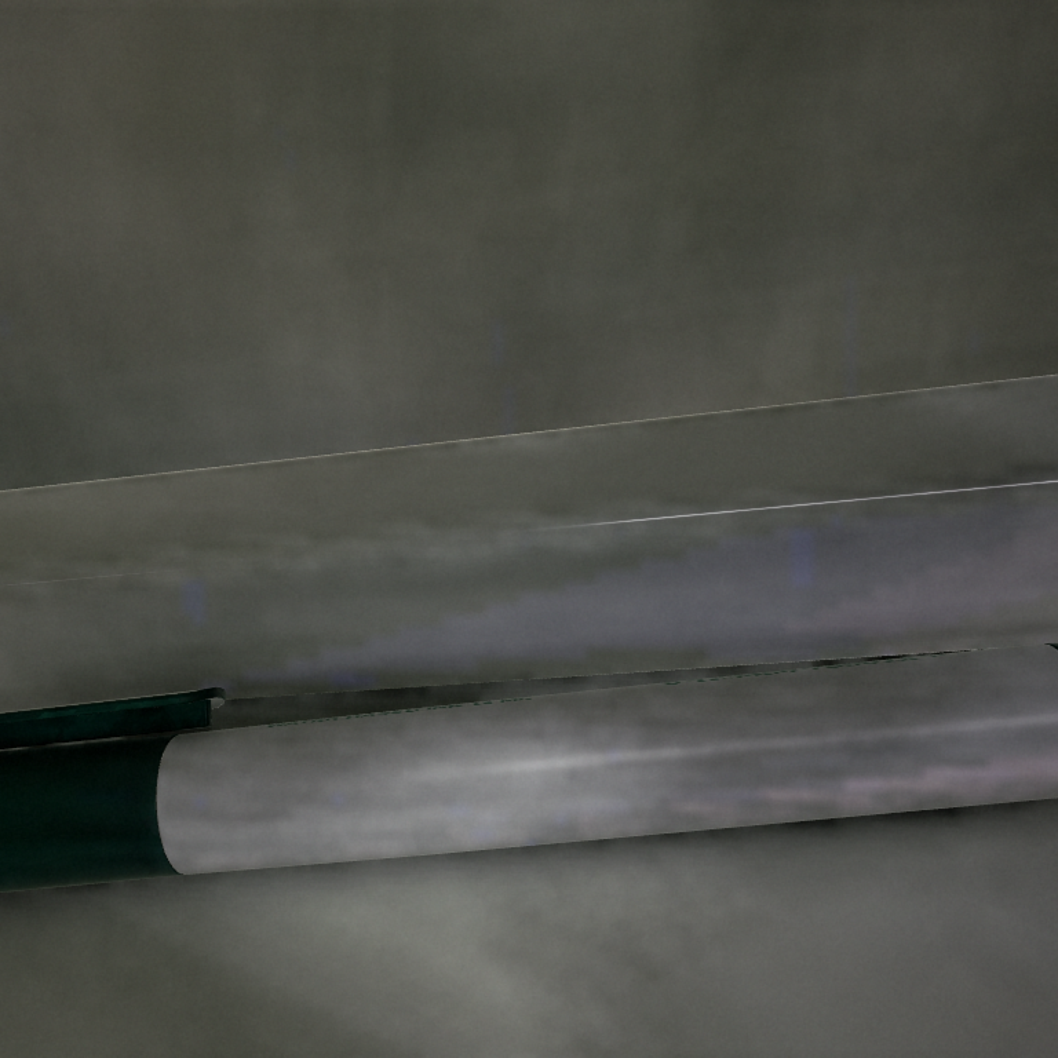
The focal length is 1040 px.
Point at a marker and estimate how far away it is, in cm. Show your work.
Location: (604, 748)
Endpoints: (629, 686), (643, 835)
Apparent span = √((643 - 629)² + (835 - 686)²) = 150 px
Actual span ≈ 1.7 cm
Depth = focal length × actual span / apparent span = 1040 × 1.7 / 150 = 11.8 cm
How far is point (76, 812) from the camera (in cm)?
12.5
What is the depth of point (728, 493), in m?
0.129
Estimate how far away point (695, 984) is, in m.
0.110
